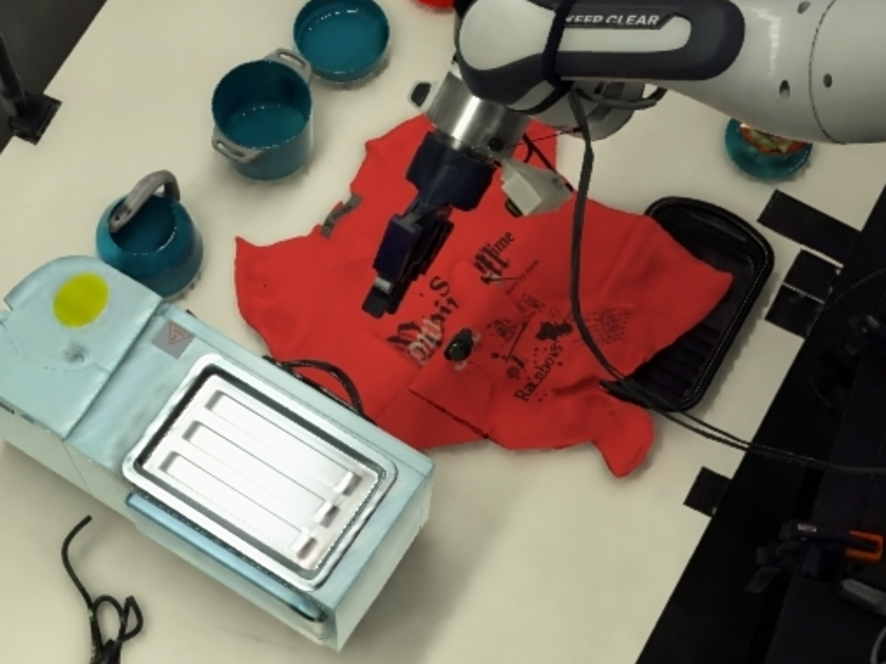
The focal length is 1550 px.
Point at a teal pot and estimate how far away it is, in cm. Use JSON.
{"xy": [275, 138], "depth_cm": 181.1}
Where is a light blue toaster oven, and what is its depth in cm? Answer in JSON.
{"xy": [34, 381], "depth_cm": 150.7}
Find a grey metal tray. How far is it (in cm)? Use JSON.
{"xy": [226, 421], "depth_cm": 150.4}
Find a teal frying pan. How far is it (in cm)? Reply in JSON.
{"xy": [336, 49], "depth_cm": 184.2}
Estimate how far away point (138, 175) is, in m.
1.806
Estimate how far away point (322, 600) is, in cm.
144.0
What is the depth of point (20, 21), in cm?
191.4
